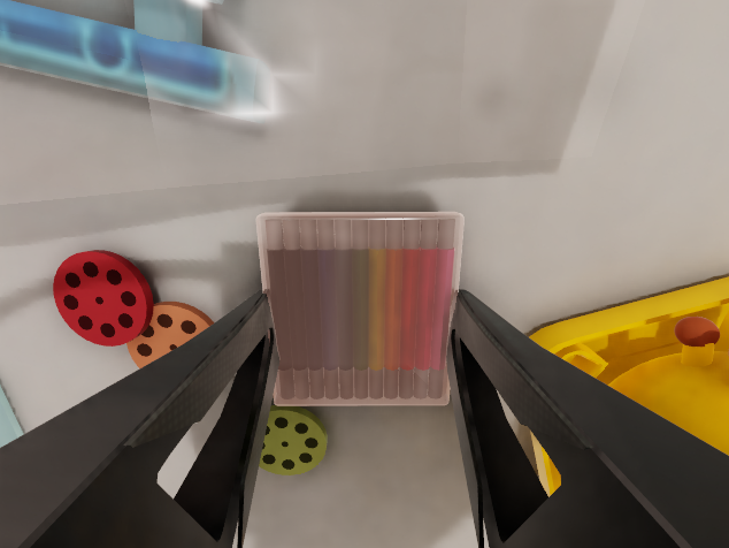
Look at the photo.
<question>So which is further, the surface at x=680, y=401 or the red disc at x=90, y=296?</question>
<answer>the red disc at x=90, y=296</answer>
<question>I want to know how far the surface at x=23, y=444 is from the camera. Use mm.</question>
<answer>42 mm</answer>
<question>Taking depth into account, what's the distance between the red disc at x=90, y=296 and the surface at x=240, y=464, in mm?</question>
<answer>70 mm</answer>
<question>Along the viewing direction, how far away is the surface at x=689, y=356, in mm?</question>
<answer>82 mm</answer>
